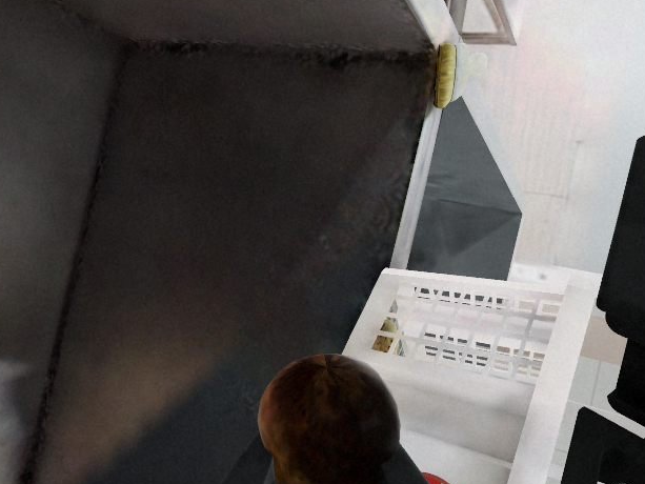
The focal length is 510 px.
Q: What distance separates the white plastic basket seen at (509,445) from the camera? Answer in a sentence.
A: Relative to the camera, the white plastic basket seen at (509,445) sits at a depth of 337 mm.
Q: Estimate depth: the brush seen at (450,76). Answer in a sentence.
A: The estimated depth of the brush seen at (450,76) from the camera is 454 mm.
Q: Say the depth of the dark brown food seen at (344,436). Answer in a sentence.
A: The depth of the dark brown food seen at (344,436) is 80 mm.
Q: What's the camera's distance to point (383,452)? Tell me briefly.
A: The range from the camera to point (383,452) is 83 mm.
